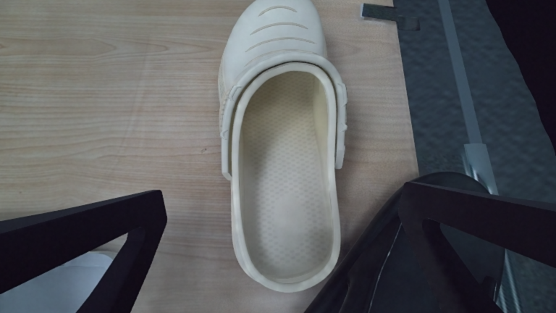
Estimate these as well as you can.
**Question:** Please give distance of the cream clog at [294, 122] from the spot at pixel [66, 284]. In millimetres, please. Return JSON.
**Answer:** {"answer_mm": 231}

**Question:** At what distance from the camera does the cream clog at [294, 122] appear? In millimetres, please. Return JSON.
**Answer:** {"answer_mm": 220}

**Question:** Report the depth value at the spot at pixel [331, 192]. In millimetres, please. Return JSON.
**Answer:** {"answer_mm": 169}

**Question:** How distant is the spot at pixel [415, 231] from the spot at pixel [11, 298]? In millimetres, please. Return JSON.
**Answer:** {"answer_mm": 294}

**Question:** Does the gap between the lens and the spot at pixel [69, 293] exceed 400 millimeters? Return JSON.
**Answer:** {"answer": false}

